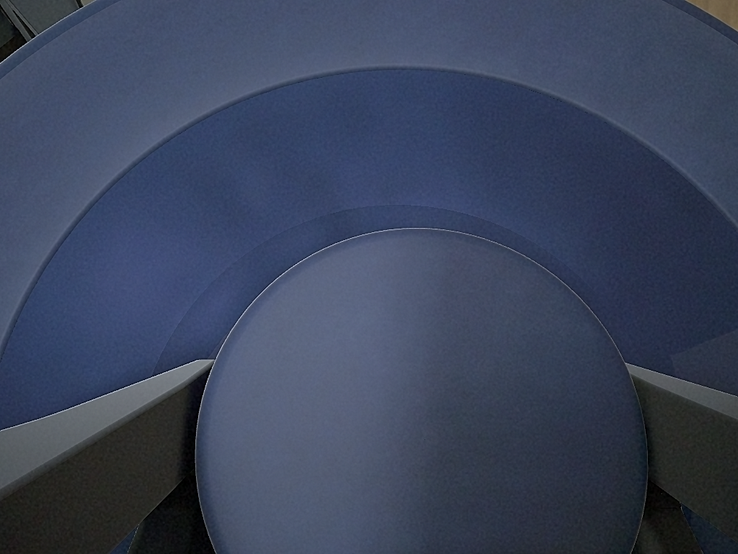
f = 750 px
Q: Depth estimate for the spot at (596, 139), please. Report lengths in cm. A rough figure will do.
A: around 10 cm
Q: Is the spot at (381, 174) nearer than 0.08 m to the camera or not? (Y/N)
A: N
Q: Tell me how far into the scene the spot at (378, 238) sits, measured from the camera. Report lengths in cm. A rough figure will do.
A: around 8 cm
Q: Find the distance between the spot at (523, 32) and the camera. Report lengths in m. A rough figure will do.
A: around 0.10 m
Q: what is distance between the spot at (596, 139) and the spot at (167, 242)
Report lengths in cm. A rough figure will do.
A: around 6 cm
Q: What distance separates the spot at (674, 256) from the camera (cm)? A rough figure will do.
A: around 10 cm
